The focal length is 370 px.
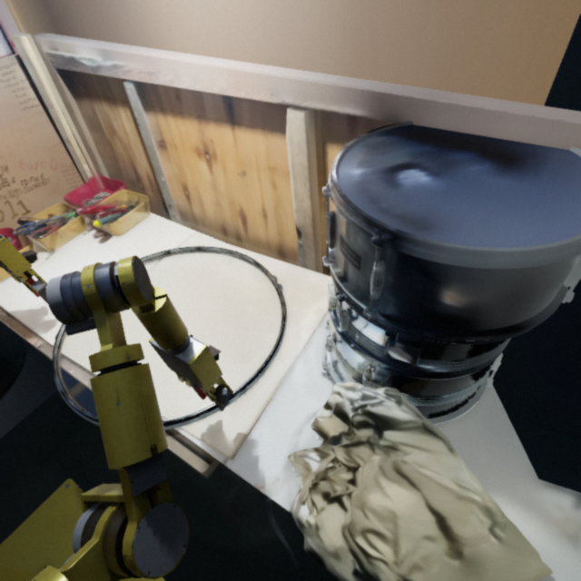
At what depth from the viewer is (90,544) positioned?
420mm

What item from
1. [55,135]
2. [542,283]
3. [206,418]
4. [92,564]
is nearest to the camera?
[92,564]

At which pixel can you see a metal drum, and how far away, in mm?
(407, 192), 517 mm

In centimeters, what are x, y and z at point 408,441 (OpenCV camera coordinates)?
(19.9, 25.6, 63.0)

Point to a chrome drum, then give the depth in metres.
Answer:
[428, 398], 0.683 metres

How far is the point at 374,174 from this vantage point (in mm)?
558

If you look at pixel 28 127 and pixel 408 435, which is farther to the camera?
pixel 28 127

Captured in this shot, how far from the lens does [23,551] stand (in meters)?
1.048

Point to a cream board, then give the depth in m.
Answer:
(226,440), 0.758 m

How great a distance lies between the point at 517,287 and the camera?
0.462 meters

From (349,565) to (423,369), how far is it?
0.340 m

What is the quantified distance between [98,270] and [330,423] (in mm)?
516

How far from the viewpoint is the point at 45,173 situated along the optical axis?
1379 millimetres

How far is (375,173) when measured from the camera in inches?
22.05

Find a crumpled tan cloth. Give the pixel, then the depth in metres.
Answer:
(392, 485), 0.607 metres

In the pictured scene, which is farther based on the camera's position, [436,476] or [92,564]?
[436,476]

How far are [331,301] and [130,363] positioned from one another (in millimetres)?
401

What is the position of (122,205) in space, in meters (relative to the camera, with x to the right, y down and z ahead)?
(-0.614, -0.309, 1.354)

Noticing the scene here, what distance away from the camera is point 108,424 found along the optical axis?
41.1cm

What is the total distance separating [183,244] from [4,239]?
500 mm

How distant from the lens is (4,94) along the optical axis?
1.196 meters
